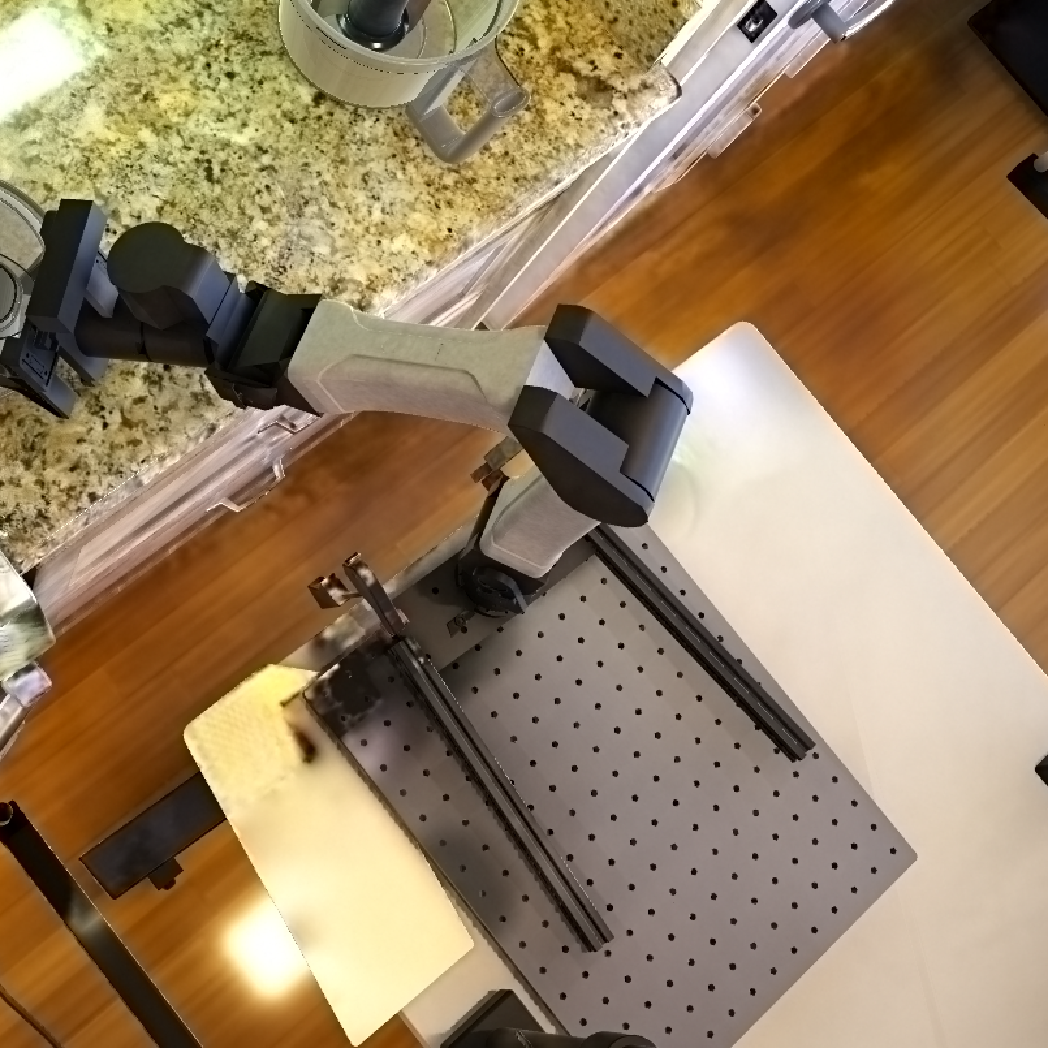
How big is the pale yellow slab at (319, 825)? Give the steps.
Physical size ≈ 28.2 cm
Opposite edges: (240, 683), (414, 997)
Size in the image = √((414 - 240)² + (997 - 683)²) = 359 px
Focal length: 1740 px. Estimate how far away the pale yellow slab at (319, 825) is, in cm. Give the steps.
Depth = focal length × physical size / size in the image = 1740 × 28.2 / 359 = 136.7 cm
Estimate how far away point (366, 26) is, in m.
1.521
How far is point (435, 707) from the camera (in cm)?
141.2
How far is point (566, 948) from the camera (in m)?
1.401
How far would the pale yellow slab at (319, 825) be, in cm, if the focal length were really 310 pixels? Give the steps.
Depth = focal length × physical size / size in the image = 310 × 28.2 / 359 = 24.4 cm
